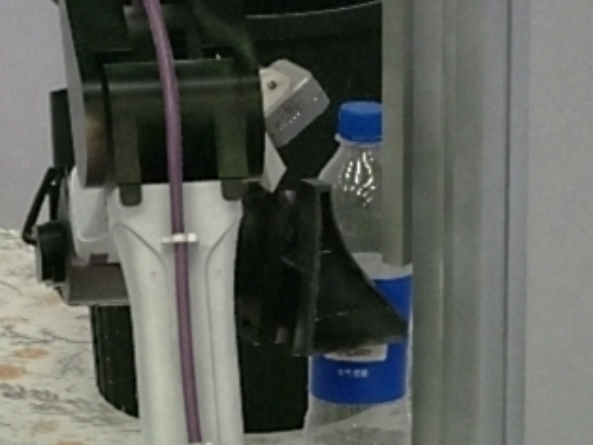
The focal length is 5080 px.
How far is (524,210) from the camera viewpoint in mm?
1962

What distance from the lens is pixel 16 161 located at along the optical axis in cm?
356.9

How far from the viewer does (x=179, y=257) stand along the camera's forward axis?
2.508 metres

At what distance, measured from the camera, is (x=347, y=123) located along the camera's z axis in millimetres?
2914

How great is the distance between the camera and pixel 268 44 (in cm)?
303.4

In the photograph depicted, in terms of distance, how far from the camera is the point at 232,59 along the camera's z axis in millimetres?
2550

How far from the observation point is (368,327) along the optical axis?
2.924 meters
